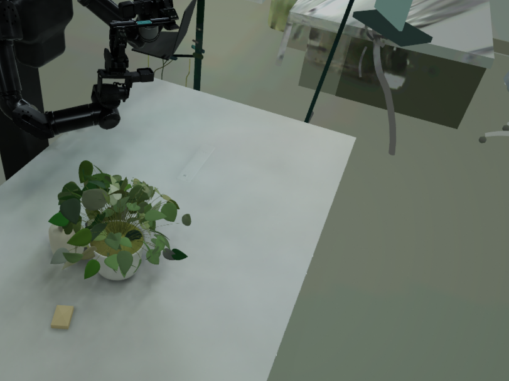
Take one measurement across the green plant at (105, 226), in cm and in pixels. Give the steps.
Physical size ~ 41.2 cm
Edge pixels: (59, 210), (186, 256)
Apparent size = sqrt((186 - 59)**2 + (256 - 210)**2) = 135 px
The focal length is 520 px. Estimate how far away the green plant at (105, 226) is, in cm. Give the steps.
Distance = focal length * physical size / apparent size = 520 * 41.2 / 135 = 158.7 cm
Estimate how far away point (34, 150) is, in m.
2.180
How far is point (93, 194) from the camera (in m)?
1.511
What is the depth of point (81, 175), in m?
1.719
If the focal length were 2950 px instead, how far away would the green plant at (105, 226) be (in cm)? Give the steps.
Distance = focal length * physical size / apparent size = 2950 * 41.2 / 135 = 900.3 cm
